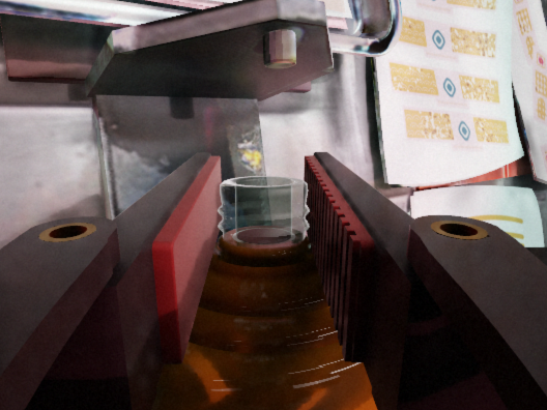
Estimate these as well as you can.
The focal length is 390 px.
Tool tip up/down in camera frame to the printed label sheet @ (x=461, y=6) = up
gripper advance to level with the printed label sheet @ (x=461, y=6) = 321 mm
the printed label sheet @ (x=461, y=6) lateral side vs the fingertips = right
